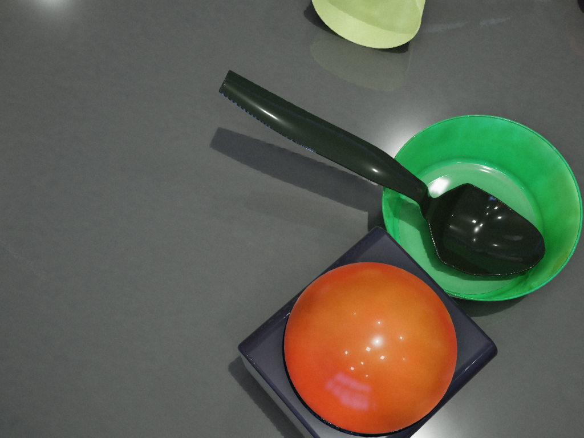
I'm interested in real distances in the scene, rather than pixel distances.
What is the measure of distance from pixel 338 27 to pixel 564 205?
201 mm

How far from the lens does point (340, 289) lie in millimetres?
399

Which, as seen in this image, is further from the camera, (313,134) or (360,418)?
(313,134)

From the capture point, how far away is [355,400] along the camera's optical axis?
0.384 m

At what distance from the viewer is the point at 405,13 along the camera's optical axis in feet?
1.856

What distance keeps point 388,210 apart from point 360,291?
0.119m

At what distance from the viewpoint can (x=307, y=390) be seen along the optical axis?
1.300 feet

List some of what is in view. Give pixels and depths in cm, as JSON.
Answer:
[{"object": "utensil", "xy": [489, 232], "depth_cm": 51.7}]

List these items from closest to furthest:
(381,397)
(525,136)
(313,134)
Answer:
(381,397) → (313,134) → (525,136)

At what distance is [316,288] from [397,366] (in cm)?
5.9

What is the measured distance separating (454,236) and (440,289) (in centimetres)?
9.1

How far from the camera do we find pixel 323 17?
56.2cm

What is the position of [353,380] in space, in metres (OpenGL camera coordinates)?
(0.029, -0.077, -0.381)

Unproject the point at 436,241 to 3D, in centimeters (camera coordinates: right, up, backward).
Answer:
(9.0, -1.4, -50.0)

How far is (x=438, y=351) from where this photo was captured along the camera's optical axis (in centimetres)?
39.1

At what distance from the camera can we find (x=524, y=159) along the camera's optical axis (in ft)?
1.686

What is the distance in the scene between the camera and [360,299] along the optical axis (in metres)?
0.391

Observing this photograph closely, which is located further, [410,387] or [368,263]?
[368,263]
